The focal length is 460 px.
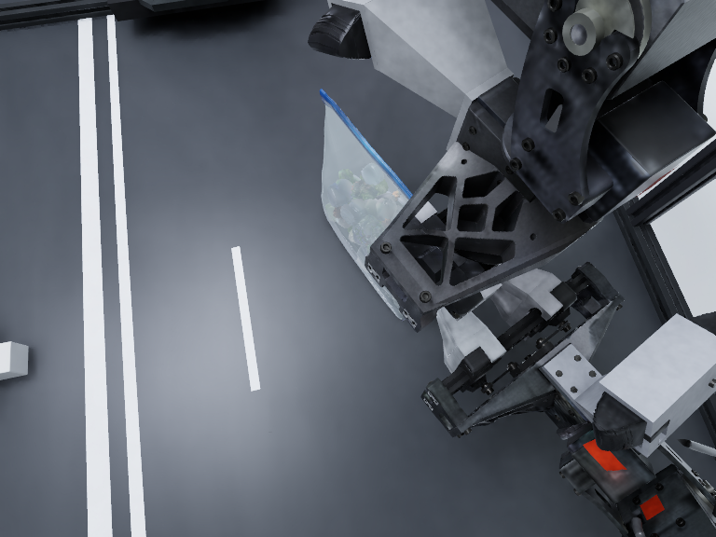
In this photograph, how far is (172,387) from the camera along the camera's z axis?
432 millimetres

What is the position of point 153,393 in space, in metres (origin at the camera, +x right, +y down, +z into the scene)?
(-0.193, 0.118, 0.430)

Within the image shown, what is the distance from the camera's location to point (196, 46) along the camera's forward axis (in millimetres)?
570

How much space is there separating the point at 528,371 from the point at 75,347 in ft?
1.352

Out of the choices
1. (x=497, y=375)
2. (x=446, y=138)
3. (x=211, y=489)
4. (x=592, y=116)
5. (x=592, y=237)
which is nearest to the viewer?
(x=592, y=116)

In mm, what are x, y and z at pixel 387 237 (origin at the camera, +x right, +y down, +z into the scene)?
(14, -15, 213)

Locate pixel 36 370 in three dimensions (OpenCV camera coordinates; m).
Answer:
(-0.307, 0.097, 0.435)

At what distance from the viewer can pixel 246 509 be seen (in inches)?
15.69

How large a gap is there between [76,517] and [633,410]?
44.0cm

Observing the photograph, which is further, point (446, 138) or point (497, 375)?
point (446, 138)

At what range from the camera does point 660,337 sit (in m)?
0.217

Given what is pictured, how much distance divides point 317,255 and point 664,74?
0.359 meters

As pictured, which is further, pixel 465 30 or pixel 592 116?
pixel 465 30

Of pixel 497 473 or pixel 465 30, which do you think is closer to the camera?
pixel 465 30

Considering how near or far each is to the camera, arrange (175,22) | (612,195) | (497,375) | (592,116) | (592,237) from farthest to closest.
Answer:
1. (175,22)
2. (592,237)
3. (497,375)
4. (612,195)
5. (592,116)

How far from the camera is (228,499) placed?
0.401 metres

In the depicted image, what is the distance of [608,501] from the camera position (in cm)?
29.9

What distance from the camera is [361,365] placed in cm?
44.1

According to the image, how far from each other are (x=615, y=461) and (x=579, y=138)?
0.217 m

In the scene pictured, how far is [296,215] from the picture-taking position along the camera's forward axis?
49.4cm

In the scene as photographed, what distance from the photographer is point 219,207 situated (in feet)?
1.627

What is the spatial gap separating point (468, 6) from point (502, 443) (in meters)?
0.364

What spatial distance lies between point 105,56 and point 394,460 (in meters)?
0.575
